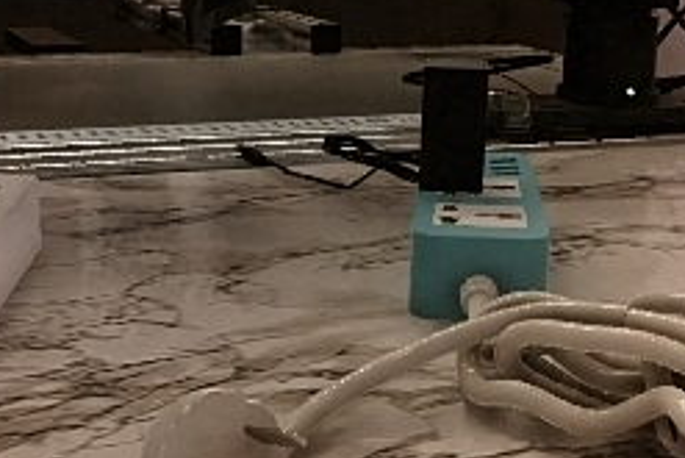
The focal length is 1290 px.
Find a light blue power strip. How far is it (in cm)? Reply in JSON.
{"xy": [478, 231], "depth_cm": 45.2}
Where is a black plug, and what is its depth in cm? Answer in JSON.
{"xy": [461, 87], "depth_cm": 49.9}
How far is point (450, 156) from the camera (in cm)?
50.5
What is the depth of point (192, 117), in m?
0.88
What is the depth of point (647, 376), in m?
0.35
